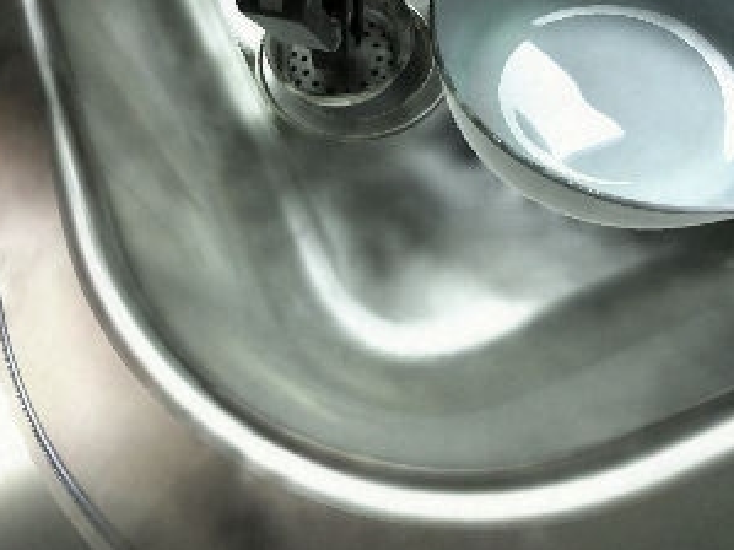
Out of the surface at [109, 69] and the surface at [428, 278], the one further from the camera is the surface at [428, 278].
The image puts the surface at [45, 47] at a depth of 12.7 cm.
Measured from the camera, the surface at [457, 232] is 26.7 cm away.
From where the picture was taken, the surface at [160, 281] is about 13.7 cm away.
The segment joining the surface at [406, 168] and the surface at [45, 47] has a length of 18.5 cm.
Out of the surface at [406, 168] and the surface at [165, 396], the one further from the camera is the surface at [406, 168].
